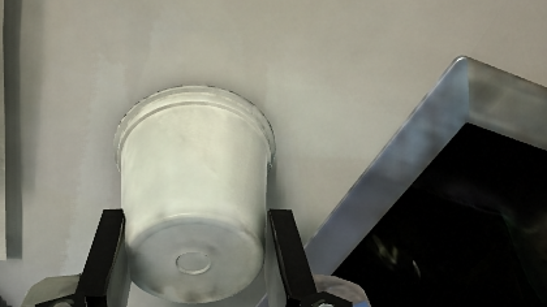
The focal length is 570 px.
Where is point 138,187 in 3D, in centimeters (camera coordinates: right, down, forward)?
(-3.5, 0.9, 14.3)

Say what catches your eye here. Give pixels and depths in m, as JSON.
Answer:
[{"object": "small white cup", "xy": [214, 146], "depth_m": 0.149}]

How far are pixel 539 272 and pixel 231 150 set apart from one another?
408mm

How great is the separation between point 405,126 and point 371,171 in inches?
0.75

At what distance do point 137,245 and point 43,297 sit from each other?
27 mm

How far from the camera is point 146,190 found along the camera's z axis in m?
0.141

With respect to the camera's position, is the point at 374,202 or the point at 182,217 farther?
the point at 374,202

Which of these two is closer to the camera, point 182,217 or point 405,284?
point 182,217

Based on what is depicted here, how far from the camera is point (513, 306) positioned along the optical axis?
419 mm

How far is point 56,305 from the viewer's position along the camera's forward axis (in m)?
0.107

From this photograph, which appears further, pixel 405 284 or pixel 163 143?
pixel 405 284

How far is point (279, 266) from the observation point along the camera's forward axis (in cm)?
12.9

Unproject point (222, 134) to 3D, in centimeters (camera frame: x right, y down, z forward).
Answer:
(-1.4, -0.5, 15.4)

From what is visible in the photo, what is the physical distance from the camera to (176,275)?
0.481 ft

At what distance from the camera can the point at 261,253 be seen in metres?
0.143

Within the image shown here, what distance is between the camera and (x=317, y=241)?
0.209 m

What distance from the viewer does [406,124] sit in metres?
0.178
